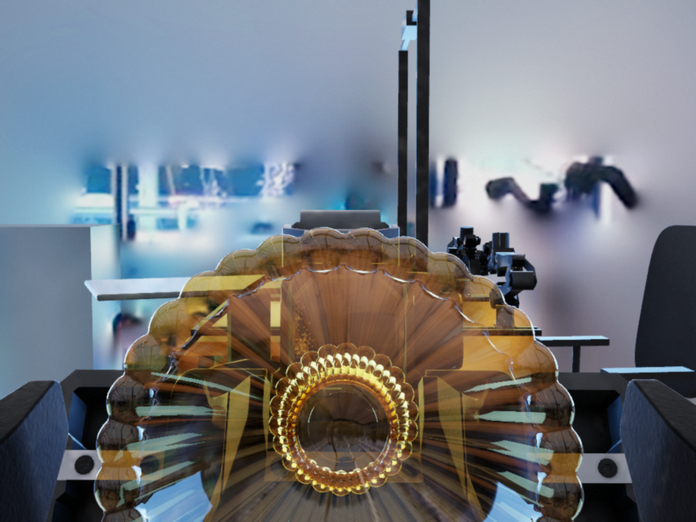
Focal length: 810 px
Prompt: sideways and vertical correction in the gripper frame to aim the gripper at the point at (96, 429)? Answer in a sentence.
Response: It's 0.084 meters left and 0.102 meters down in the gripper's frame.

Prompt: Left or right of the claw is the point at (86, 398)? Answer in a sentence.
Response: In this image, the point at (86, 398) sits on the gripper's left.

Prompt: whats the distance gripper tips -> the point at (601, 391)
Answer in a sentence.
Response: Right now, the point at (601, 391) is 0.167 meters from the gripper tips.

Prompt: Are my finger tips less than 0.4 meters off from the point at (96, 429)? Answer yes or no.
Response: yes

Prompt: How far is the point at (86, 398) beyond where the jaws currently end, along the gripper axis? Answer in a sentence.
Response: In the gripper's forward direction, the gap from the tips to the point at (86, 398) measures 0.126 meters.

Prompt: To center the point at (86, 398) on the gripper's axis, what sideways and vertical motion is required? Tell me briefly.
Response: Go 0.086 meters left and 0.091 meters down.

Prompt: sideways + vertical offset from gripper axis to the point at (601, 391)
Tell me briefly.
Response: The gripper should go 0.082 meters right and 0.084 meters down.

